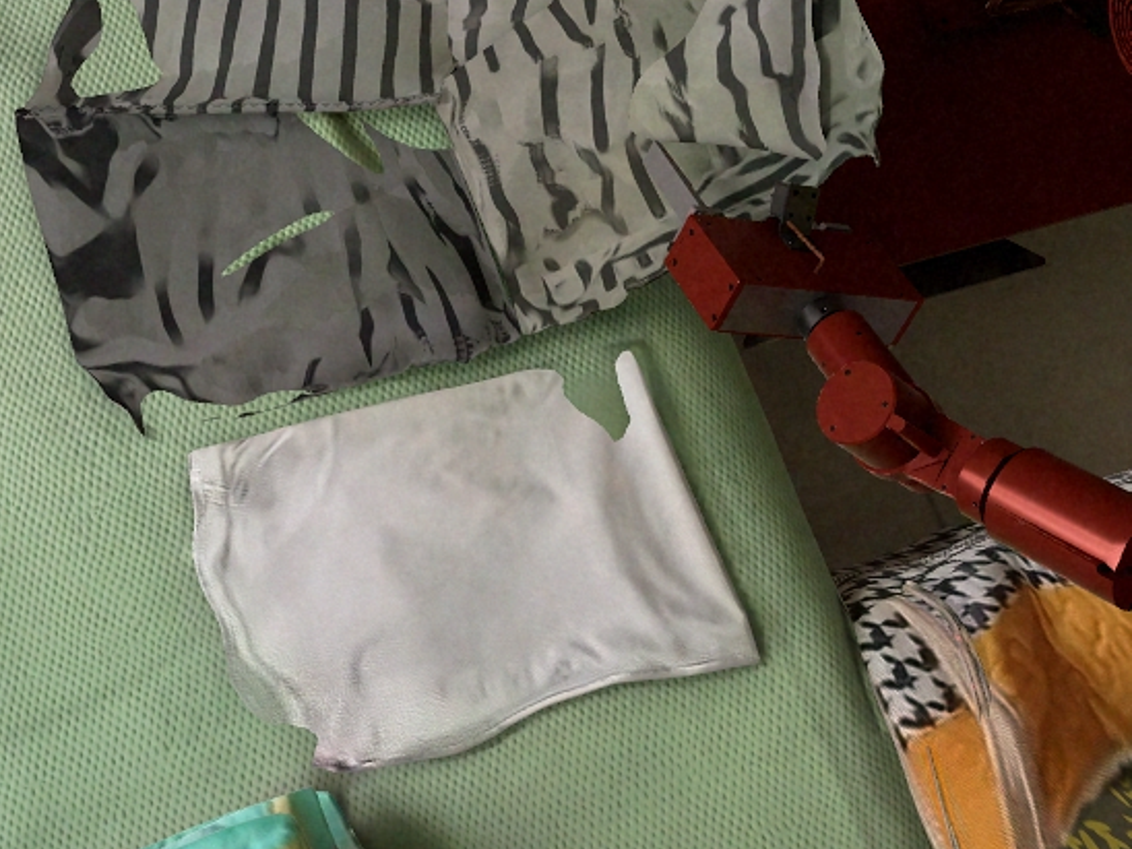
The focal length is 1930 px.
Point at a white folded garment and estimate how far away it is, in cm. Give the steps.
Position in the image: (358, 633)
Edge pixels: (221, 629), (698, 504)
Span in the image = √((698 - 221)² + (629 - 504)²) = 493 px
True span ≈ 35.1 cm
Distance = focal length · true span / span in the image = 1930 · 35.1 / 493 = 137.4 cm
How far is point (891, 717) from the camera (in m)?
1.356
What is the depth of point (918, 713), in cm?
134.7
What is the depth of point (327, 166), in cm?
148.0
